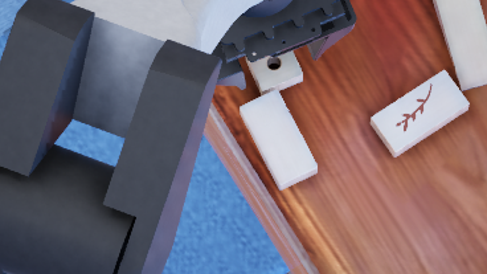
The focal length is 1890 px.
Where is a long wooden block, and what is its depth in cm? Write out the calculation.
Location: (463, 36)
Opposite edges: (442, 28), (484, 15)
Apparent size = sqrt((484 - 442)^2 + (28 - 15)^2) = 44 px
True size ≈ 3.0 cm
Distance from the camera = focal length * true size / apparent size = 1890 * 3.0 / 44 = 128.9 cm
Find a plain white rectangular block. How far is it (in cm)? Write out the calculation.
Location: (273, 113)
Opposite edges: (257, 98), (300, 181)
Apparent size = sqrt((300 - 257)^2 + (181 - 98)^2) = 93 px
True size ≈ 6.3 cm
Distance from the camera = focal length * true size / apparent size = 1890 * 6.3 / 93 = 128.0 cm
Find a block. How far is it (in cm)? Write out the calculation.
Location: (416, 106)
Opposite edges: (381, 138), (457, 88)
Apparent size = sqrt((457 - 381)^2 + (138 - 88)^2) = 91 px
True size ≈ 6.2 cm
Distance from the camera = focal length * true size / apparent size = 1890 * 6.2 / 91 = 128.8 cm
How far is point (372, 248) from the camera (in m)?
1.25
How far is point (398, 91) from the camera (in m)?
1.29
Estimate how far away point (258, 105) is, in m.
1.27
